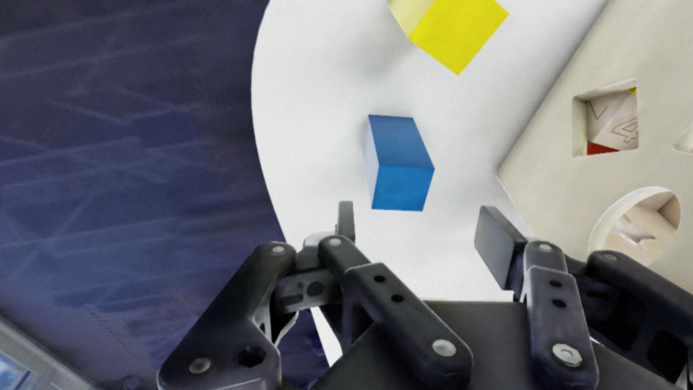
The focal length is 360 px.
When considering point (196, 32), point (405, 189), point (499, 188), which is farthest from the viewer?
point (196, 32)

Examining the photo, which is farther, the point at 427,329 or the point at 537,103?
the point at 537,103

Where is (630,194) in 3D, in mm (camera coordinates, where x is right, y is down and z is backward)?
(128, 0, -161)

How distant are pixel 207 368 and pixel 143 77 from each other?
106.9 centimetres

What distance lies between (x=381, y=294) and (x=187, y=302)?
1.662 m

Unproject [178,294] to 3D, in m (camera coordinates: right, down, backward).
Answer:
(-0.698, 0.414, -1.508)

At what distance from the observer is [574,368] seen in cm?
7.0

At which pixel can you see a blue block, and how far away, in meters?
(394, 155), 0.191 meters

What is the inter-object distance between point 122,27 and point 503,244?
104.0 cm

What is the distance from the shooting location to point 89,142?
1.065 meters

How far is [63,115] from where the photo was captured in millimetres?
1010

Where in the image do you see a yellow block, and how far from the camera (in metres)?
(426, 11), 0.139 metres

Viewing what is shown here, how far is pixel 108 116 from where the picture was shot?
1017mm

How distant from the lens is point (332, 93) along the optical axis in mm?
220

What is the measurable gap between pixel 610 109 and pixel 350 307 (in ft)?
0.597

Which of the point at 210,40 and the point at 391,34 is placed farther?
the point at 210,40

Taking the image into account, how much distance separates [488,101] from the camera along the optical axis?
0.745 feet

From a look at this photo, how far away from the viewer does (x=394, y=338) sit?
0.259 feet

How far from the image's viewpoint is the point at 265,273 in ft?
0.340
